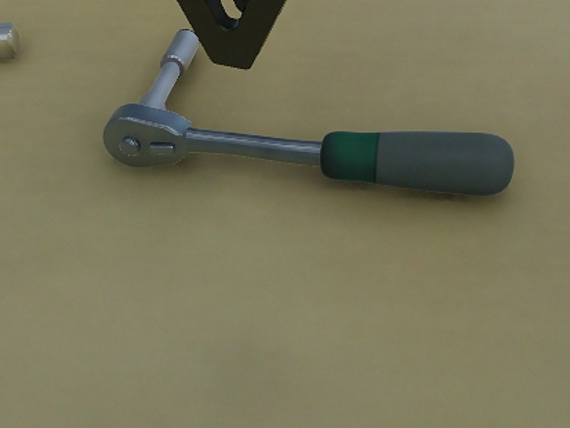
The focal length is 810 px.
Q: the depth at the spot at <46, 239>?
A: About 11.7 inches from the camera.
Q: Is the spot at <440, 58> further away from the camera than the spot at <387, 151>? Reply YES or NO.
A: YES
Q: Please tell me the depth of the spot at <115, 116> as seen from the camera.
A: Close to 12.1 inches.
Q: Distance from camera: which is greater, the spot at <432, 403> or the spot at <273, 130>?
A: The farther one is the spot at <273, 130>.
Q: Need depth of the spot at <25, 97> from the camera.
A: Around 14.3 inches.
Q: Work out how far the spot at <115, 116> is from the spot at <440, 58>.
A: Roughly 5.8 inches.
